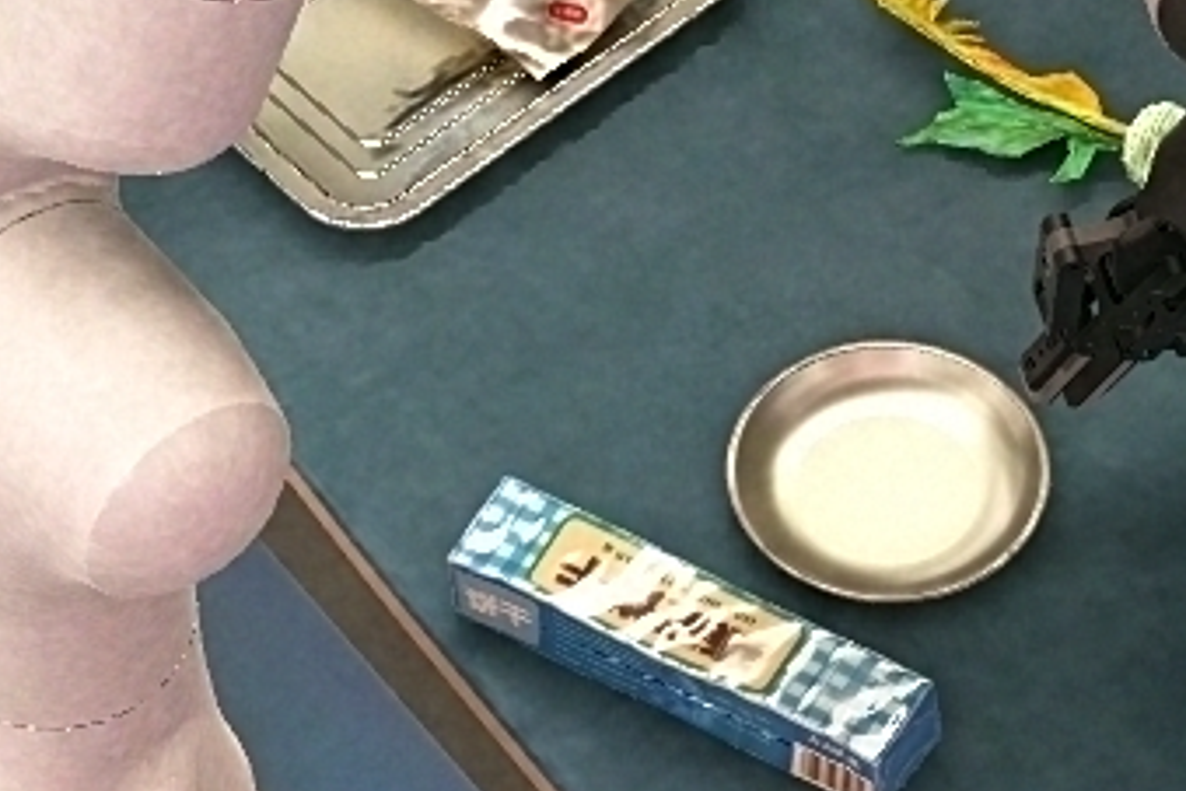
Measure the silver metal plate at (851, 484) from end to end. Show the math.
Physical size ~ 13.5 cm
Endpoints: (727, 470), (1048, 470)
Apparent size = 1048 - 727 = 321 px
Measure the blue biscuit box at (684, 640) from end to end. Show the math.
Physical size ~ 21.1 cm
Endpoints: (465, 535), (923, 756)
Apparent size = sqrt((923 - 465)**2 + (756 - 535)**2) = 509 px
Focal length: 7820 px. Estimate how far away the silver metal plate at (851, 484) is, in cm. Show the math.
Distance = focal length * physical size / apparent size = 7820 * 13.5 / 321 = 328.9 cm
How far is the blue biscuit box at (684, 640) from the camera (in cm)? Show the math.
Distance = focal length * physical size / apparent size = 7820 * 21.1 / 509 = 324.2 cm
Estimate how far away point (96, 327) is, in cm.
284.6
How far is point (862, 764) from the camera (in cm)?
317.7
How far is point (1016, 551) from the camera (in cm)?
326.4
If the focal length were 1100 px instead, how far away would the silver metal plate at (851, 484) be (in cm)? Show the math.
Distance = focal length * physical size / apparent size = 1100 * 13.5 / 321 = 46.3 cm
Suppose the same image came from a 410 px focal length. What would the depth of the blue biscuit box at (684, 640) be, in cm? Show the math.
Distance = focal length * physical size / apparent size = 410 * 21.1 / 509 = 17.0 cm
